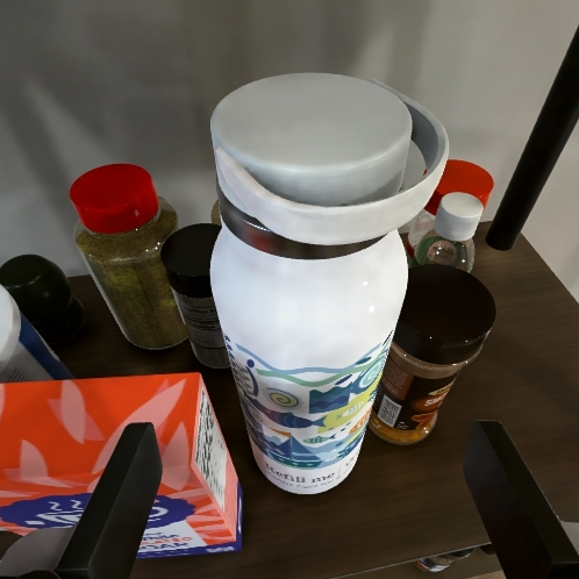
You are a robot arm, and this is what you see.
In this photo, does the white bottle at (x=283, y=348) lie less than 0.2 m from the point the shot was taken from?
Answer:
yep
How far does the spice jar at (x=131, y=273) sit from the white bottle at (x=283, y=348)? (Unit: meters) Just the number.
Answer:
0.185
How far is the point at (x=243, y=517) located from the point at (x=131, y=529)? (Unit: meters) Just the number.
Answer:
0.204
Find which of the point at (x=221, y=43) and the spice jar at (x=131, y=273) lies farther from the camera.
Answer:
point at (x=221, y=43)
